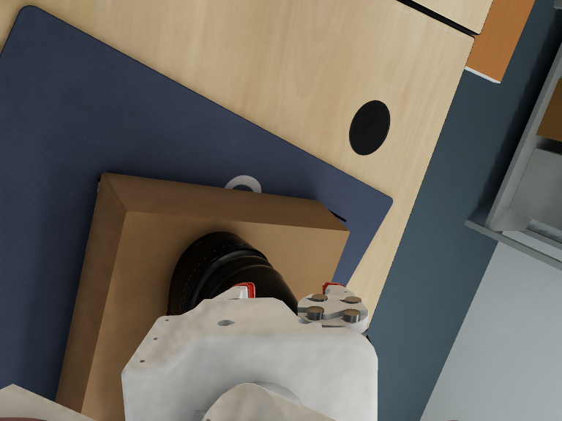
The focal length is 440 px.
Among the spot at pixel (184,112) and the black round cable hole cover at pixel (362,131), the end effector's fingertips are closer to the spot at pixel (184,112).
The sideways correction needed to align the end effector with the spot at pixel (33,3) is 140 millimeters to the left.
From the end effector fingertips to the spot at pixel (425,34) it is 336 millimeters.
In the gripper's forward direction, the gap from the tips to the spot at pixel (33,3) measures 63 millimeters.
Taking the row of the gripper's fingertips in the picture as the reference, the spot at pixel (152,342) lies below it.
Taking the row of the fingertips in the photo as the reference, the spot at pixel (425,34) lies above it.
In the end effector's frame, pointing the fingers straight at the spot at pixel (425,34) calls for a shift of 141 millimeters to the right and 171 millimeters up.
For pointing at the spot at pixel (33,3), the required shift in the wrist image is up.
